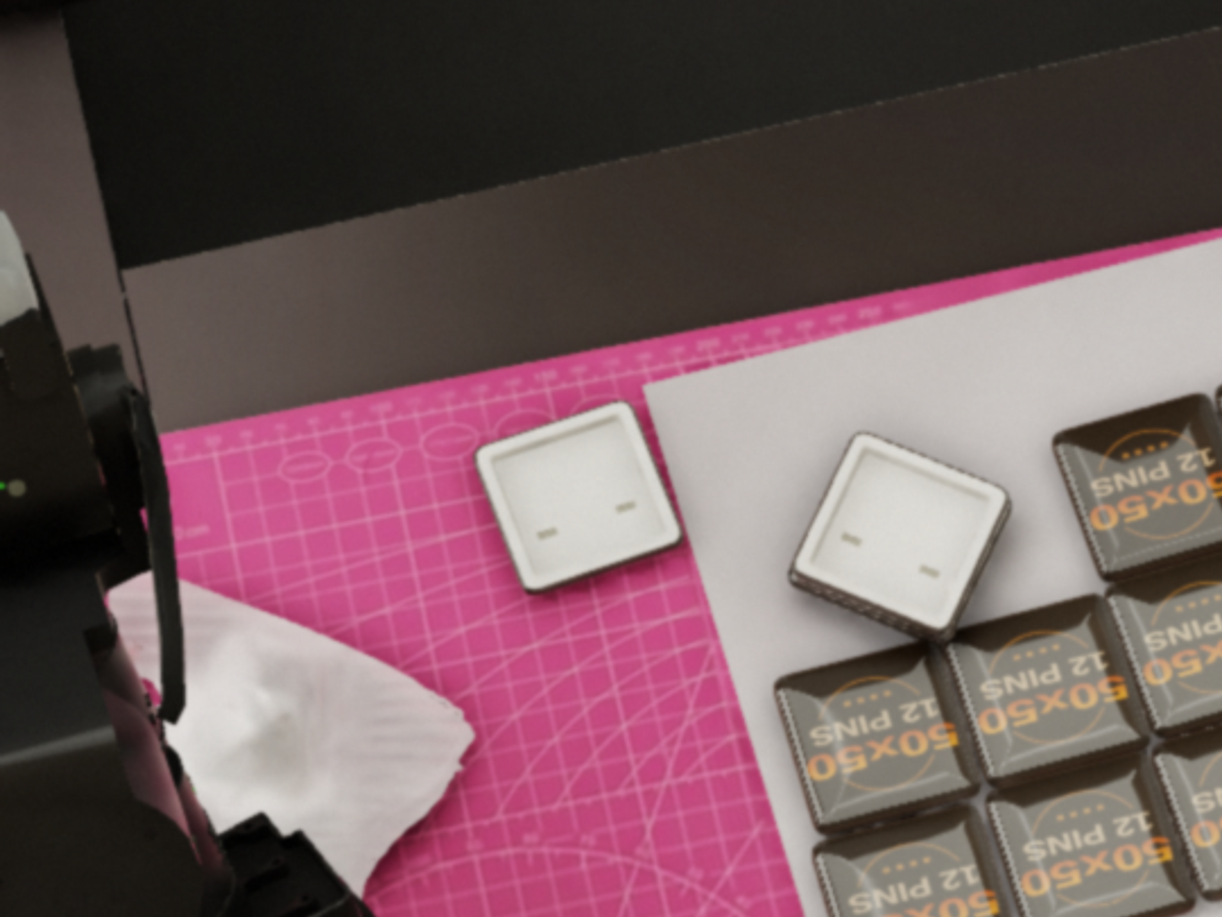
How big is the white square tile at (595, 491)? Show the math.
Physical size ≈ 5.0 cm
Opposite edges: (498, 524), (658, 471)
Apparent size = √((658 - 498)² + (524 - 471)²) = 169 px
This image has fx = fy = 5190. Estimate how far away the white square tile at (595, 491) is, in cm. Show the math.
Distance from the camera = focal length × physical size / apparent size = 5190 × 5.0 / 169 = 153.6 cm
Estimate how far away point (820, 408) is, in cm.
155.2
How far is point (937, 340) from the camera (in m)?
1.56
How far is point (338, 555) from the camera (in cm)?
152.9
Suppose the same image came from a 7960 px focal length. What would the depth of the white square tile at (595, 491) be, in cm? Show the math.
Distance from the camera = focal length × physical size / apparent size = 7960 × 5.0 / 169 = 235.5 cm
